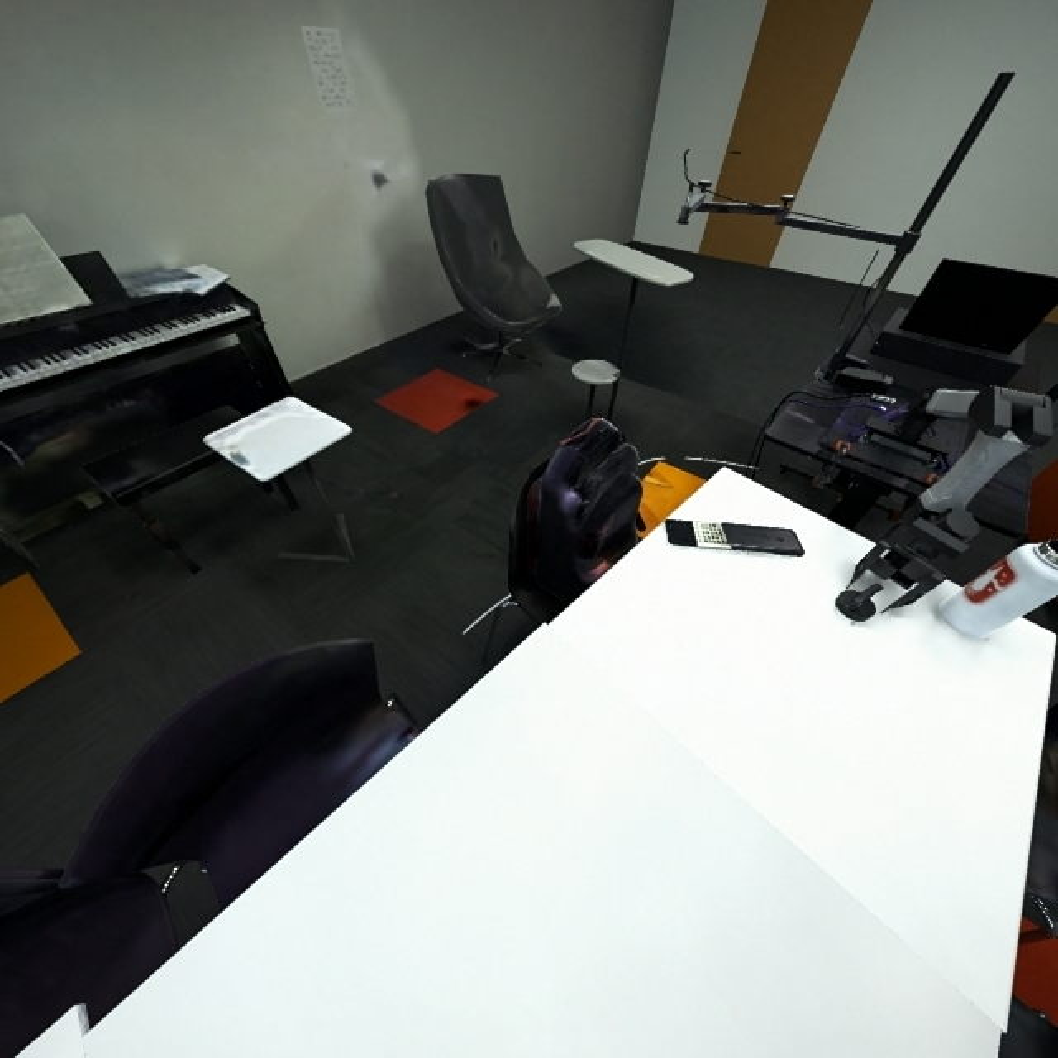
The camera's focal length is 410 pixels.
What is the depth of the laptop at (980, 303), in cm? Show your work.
True size ≈ 26.6 cm
Edge pixels: (973, 346), (987, 264)
Size in pixels = √((987 − 973)² + (346 − 264)²) = 83 px
Distance from the camera = focal length × true size / size in pixels = 410 × 26.6 / 83 = 131.4 cm
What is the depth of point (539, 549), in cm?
111.0
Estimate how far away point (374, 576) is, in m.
1.814
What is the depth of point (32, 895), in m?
0.624
